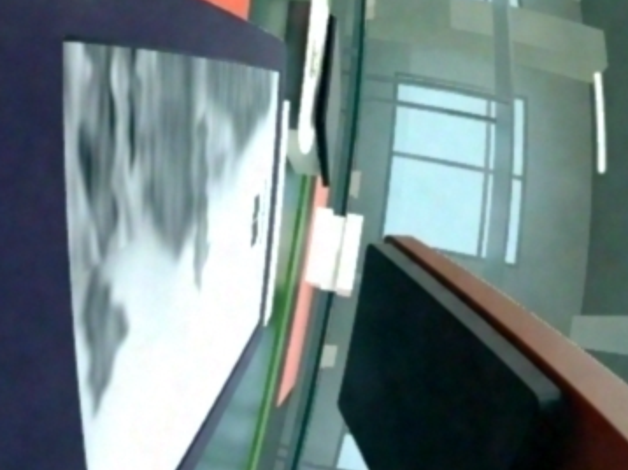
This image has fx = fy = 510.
closer to camera (the surface at (218, 56) vs the surface at (216, 274))	The surface at (218, 56)
Euclidean the surface at (167, 34)–the surface at (216, 274)	6 cm
farther from lens, the surface at (167, 34) or the surface at (618, 423)	The surface at (167, 34)
range to the surface at (193, 230)	10 cm
the surface at (195, 413) depth	12 cm
Euclidean distance the surface at (193, 230) to the surface at (195, 413)	5 cm
